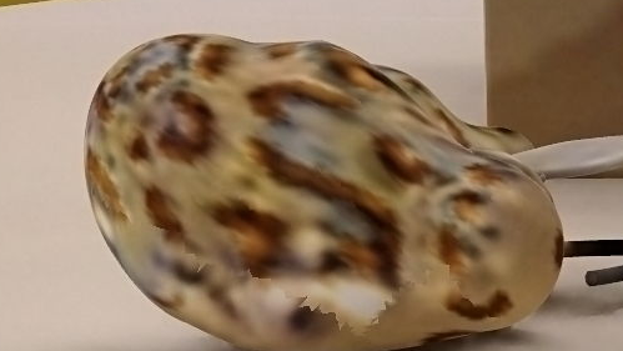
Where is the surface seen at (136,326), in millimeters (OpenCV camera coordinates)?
(-21, 18, 364)

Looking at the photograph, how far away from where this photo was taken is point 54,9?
0.717 metres

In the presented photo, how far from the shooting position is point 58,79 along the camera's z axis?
0.592 metres

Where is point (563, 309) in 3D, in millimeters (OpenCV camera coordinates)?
(31, 16, 366)

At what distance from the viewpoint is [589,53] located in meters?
0.453

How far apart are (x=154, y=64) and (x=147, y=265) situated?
2.3cm

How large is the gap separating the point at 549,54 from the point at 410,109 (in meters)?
0.121

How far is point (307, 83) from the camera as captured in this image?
0.334m

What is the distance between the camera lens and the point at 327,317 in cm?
33.0

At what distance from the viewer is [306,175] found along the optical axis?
329 millimetres

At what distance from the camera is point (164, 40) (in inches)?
13.48

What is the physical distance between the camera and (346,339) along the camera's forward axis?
332 mm

